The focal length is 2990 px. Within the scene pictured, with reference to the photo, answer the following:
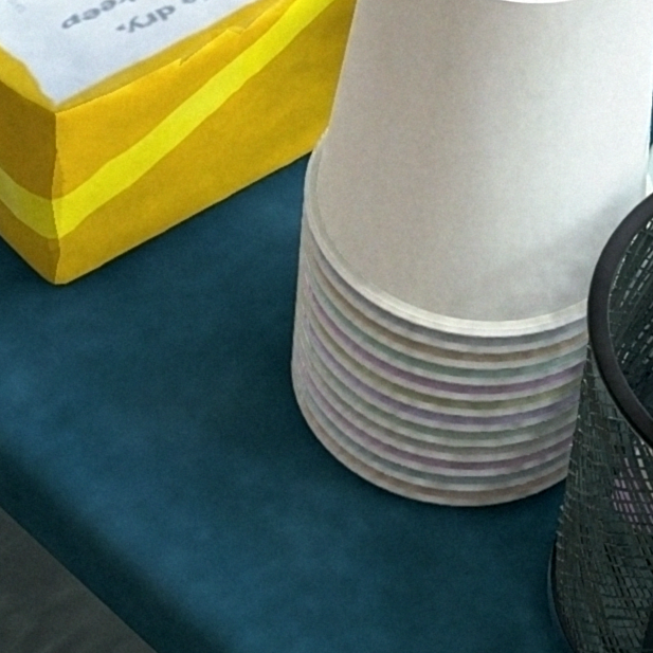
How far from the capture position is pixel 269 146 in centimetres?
69.5

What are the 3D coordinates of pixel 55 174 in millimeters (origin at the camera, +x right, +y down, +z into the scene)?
(-58, -33, 646)

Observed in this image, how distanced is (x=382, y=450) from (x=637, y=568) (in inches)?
3.21

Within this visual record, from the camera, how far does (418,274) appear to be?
0.595 metres

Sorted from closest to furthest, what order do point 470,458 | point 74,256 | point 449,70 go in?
point 449,70
point 470,458
point 74,256

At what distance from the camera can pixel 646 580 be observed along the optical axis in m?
0.577

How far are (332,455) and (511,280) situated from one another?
0.081 meters

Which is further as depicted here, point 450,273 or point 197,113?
point 197,113

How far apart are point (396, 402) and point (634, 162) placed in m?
0.076

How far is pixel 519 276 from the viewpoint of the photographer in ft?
1.942

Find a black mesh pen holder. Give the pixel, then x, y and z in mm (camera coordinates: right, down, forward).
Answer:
(599, 578), at (54, 50, 593)

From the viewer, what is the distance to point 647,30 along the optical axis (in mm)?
566

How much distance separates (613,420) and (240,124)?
0.500ft

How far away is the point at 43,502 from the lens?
0.651 metres

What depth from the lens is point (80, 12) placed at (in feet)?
2.122

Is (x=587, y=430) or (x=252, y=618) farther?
(x=252, y=618)

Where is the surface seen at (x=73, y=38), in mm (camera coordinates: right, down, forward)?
(-54, -62, 642)

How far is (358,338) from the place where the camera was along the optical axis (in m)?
0.617
